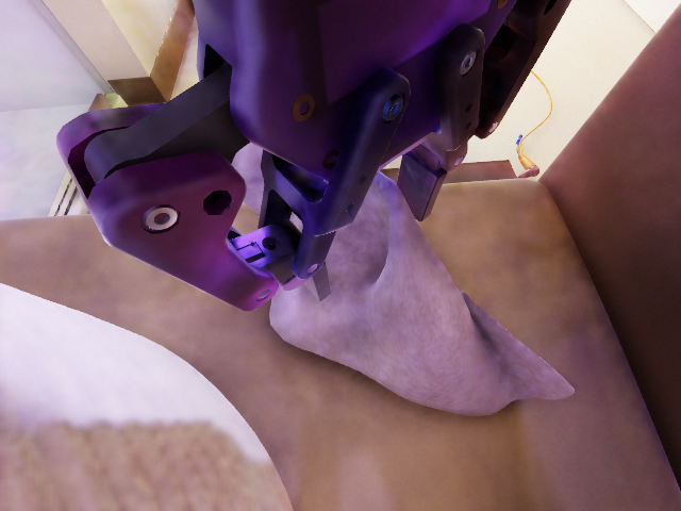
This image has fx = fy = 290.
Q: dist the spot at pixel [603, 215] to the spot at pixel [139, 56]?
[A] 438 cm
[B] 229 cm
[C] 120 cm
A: [C] 120 cm
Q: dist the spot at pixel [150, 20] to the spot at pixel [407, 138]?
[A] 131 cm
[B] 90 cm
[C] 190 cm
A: [A] 131 cm
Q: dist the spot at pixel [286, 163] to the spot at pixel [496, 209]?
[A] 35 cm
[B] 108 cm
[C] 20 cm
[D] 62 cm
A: [C] 20 cm
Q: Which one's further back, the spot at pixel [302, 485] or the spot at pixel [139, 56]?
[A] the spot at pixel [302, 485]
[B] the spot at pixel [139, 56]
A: [B] the spot at pixel [139, 56]
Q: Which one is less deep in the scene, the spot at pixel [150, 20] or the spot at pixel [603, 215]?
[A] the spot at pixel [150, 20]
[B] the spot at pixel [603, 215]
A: [B] the spot at pixel [603, 215]
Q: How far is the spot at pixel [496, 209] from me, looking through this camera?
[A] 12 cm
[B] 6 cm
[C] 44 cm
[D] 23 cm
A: [D] 23 cm
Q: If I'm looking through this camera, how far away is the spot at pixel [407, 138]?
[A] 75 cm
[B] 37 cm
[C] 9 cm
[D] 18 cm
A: [C] 9 cm
